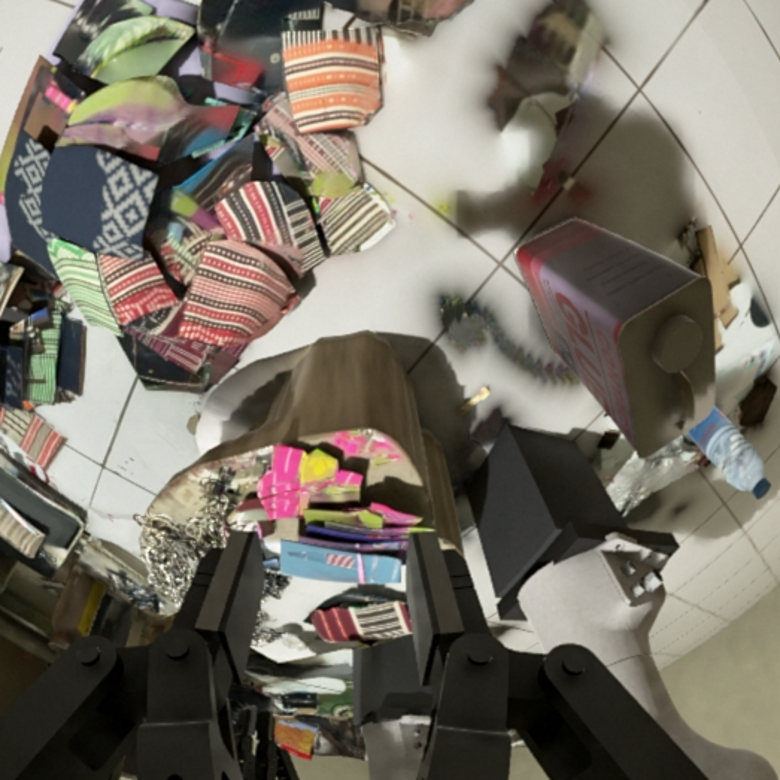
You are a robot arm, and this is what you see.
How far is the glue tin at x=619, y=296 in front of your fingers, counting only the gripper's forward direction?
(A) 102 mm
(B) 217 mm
B
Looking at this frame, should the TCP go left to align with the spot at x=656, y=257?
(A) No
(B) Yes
A
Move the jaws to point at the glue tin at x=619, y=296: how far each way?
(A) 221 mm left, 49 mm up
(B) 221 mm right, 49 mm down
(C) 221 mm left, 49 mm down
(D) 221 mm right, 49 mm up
D
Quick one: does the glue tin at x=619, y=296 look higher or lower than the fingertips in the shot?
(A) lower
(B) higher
B
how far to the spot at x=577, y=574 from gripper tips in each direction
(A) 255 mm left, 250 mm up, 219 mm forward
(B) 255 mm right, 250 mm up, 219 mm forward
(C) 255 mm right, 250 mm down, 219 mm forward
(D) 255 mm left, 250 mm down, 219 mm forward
C
